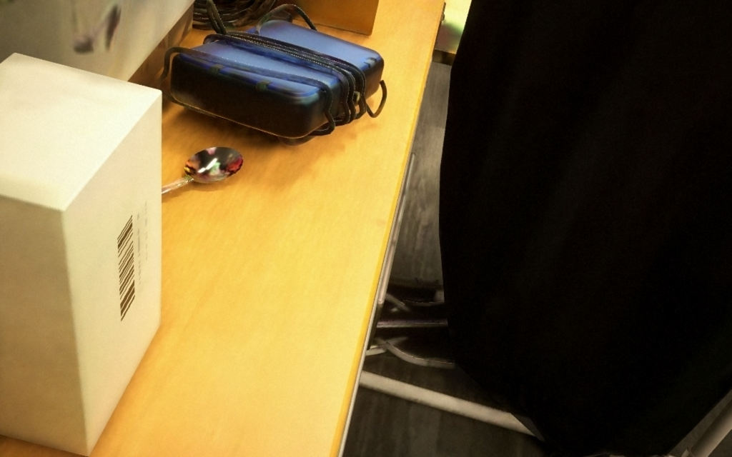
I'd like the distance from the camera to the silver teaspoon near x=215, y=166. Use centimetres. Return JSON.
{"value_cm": 43.2}
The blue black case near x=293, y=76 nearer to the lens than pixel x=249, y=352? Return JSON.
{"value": false}
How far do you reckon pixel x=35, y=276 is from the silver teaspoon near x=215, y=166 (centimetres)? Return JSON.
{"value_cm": 22.2}
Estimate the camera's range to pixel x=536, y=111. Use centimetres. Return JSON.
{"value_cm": 117.0}
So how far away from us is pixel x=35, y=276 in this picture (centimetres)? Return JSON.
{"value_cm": 21.6}
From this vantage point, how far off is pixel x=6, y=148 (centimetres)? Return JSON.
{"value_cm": 21.3}
